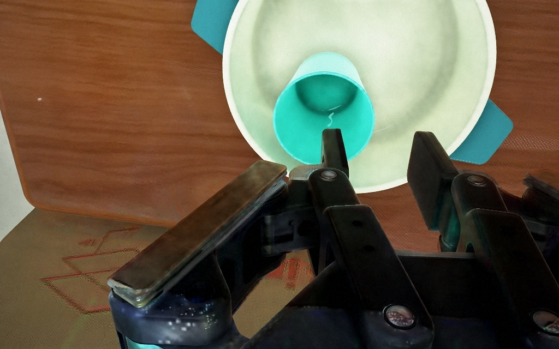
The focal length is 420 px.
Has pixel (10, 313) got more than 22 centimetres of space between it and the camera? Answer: yes
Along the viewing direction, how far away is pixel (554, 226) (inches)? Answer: 4 inches from the camera.
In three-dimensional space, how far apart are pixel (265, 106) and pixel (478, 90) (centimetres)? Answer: That's roughly 12 centimetres.
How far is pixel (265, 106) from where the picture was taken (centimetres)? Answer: 25 centimetres.
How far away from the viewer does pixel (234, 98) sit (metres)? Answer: Roughly 0.21 metres.
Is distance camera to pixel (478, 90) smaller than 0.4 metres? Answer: yes
